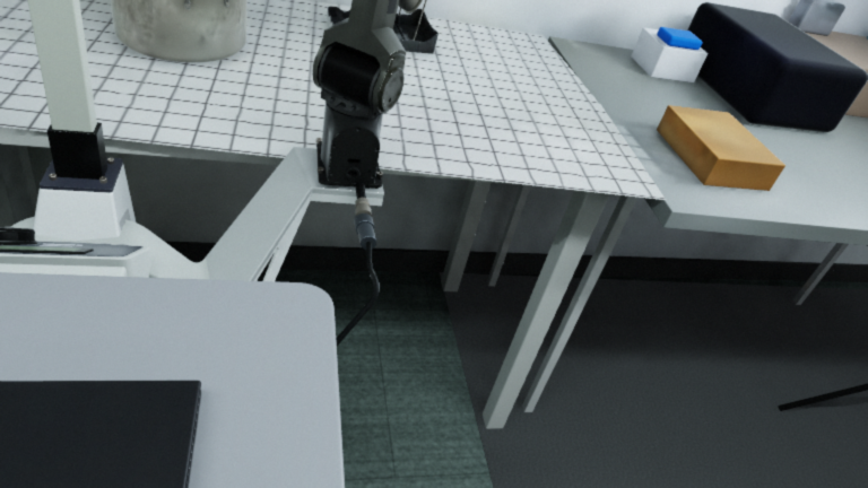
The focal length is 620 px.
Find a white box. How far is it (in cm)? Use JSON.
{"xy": [669, 64], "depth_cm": 135.0}
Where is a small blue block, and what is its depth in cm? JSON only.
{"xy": [677, 35], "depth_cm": 132.7}
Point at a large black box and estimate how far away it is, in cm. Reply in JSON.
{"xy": [801, 77], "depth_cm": 119.8}
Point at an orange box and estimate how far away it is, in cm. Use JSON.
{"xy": [699, 130], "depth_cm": 105.3}
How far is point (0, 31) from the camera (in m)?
0.939
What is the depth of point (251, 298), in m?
0.538
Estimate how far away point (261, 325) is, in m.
0.517
